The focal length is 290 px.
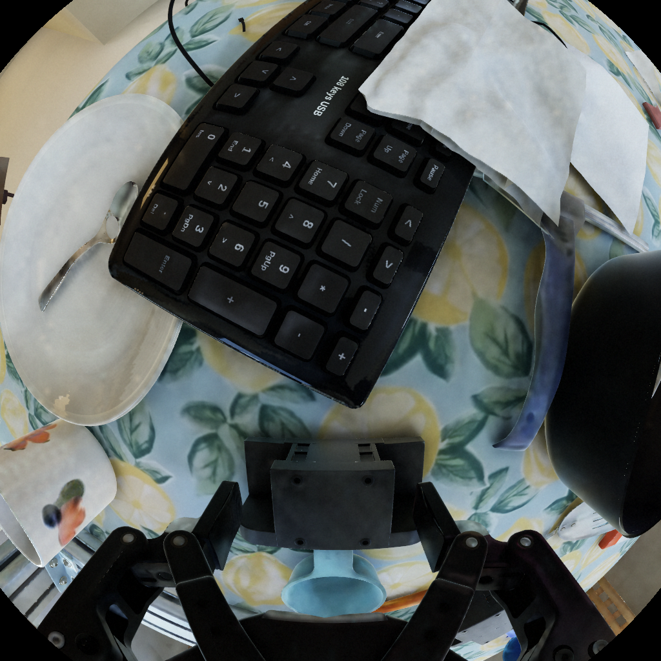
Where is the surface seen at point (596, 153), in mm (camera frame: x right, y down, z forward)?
(212, -141, 128)

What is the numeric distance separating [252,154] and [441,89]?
88mm

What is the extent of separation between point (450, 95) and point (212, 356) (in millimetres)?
179

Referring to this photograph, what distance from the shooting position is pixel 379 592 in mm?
139

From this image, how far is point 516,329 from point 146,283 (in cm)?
19.5

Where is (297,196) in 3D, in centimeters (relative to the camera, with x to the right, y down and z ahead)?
(-1.3, -5.2, 10.4)

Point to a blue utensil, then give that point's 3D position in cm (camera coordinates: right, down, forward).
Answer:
(556, 275), at (11.5, -2.8, 11.4)

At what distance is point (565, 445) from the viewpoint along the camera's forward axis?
0.117m

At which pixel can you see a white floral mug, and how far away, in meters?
(61,459), 0.119 meters

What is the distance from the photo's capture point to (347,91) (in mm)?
101

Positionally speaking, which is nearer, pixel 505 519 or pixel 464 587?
pixel 464 587

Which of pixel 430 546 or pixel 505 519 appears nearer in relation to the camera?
pixel 430 546

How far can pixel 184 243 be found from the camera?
0.339 feet

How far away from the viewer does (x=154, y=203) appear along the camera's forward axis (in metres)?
0.100

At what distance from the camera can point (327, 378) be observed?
11.0 centimetres

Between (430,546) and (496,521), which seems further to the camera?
(496,521)

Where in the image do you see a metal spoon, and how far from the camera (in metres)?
(124,198), 0.129 metres

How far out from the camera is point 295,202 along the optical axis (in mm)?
101

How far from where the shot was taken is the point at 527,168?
0.094 metres

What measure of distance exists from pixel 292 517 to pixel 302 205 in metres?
0.132

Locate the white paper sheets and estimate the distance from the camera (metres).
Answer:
[489, 71], 0.089 metres
